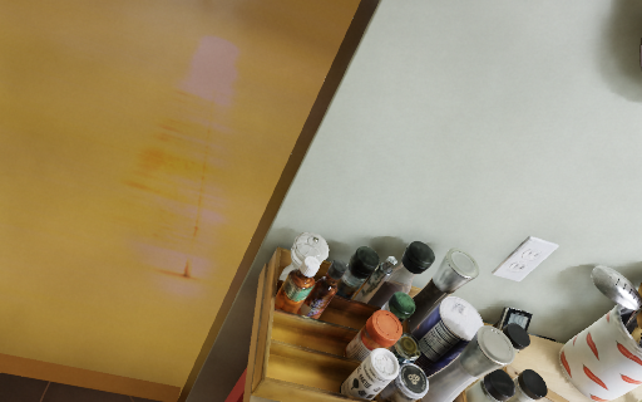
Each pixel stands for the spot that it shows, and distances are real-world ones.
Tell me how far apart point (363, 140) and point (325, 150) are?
0.061m

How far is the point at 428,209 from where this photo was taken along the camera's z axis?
0.820 m

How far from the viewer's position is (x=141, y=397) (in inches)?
60.30

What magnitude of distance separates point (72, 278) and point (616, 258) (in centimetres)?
169.3

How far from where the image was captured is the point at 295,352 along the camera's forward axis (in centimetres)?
76.1

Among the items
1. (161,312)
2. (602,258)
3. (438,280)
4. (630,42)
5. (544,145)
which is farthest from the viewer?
(161,312)

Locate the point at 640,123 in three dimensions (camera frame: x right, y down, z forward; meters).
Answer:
(0.472, -0.114, 0.699)

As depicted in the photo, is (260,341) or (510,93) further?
(260,341)

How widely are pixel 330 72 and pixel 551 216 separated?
459 millimetres

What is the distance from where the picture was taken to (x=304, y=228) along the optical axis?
2.804 feet

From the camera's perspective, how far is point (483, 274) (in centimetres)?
93.7

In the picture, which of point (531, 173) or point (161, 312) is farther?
point (161, 312)

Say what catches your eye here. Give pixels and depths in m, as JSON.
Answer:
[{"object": "white shaker", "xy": [363, 381], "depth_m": 0.713}, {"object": "slotted spoon", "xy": [618, 288], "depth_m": 0.869}]

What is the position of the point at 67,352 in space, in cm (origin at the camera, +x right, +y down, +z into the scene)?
(-82.7, 49.2, 154.0)

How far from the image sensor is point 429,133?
715 mm

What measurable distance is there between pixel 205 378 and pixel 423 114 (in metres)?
0.920

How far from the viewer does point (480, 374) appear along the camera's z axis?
0.725 meters

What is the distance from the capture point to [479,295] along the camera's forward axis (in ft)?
3.228
